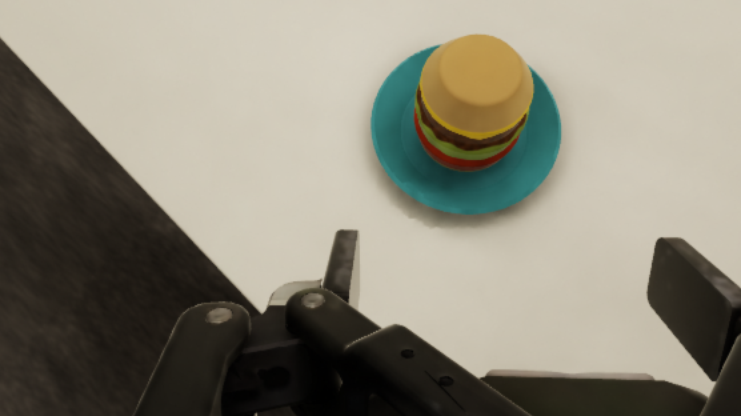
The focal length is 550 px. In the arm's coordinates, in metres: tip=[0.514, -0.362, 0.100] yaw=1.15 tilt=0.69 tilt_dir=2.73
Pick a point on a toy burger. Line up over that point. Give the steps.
Toy burger: at (464, 119)
Going straight down, the gripper lands at: (463, 288)
Offset right in the image: about -0.004 m
Offset up in the image: about 0.061 m
Image right, in the arm's axes = (cos(yaw), sin(yaw)) = (cos(1.15), sin(1.15)) = (0.408, 0.913)
Image up, in the arm's axes = (-sin(yaw), cos(yaw)) = (-0.913, 0.408)
Move = offset right * image right + offset up * image up = -0.004 * (0.408, 0.913) + 0.061 * (-0.913, 0.408) = (-0.057, 0.021) m
Goal = tip + move = (0.514, -0.362) + (-0.057, 0.021) = (0.457, -0.341) m
Distance to move = sqrt((-0.057)^2 + 0.021^2) = 0.061 m
Already lined up (within 0.02 m)? 0.061 >= 0.02, so no
